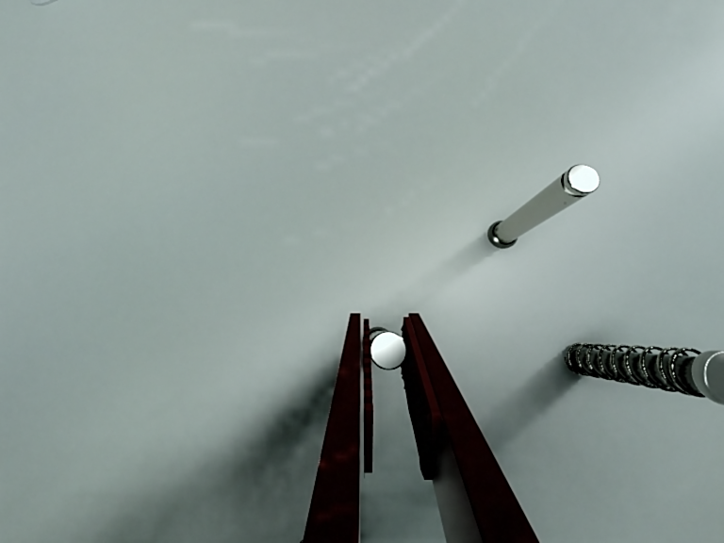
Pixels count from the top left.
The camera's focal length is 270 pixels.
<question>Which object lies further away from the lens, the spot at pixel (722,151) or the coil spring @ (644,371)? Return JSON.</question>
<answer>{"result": "spot at pixel (722,151)"}</answer>
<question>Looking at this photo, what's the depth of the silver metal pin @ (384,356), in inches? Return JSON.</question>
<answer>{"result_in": 3.3}</answer>
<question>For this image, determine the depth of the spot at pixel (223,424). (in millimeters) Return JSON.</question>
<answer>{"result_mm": 134}</answer>
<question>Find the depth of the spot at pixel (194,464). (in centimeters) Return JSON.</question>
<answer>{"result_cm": 13.0}</answer>
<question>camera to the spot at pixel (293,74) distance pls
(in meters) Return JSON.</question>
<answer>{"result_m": 0.181}</answer>
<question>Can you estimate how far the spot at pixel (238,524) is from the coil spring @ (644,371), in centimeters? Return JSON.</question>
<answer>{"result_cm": 18.1}</answer>
